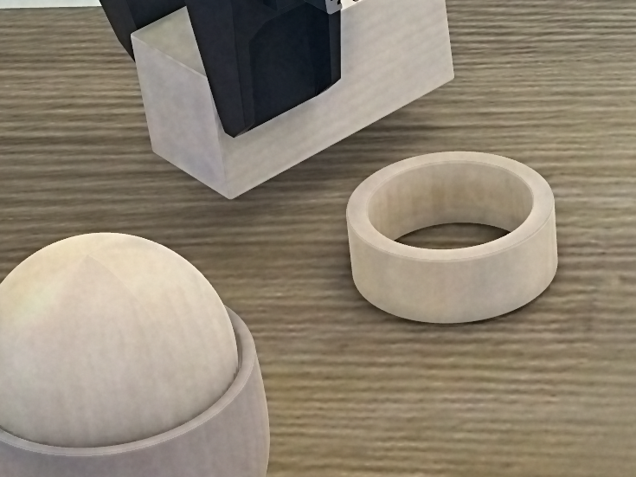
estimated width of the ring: 4cm
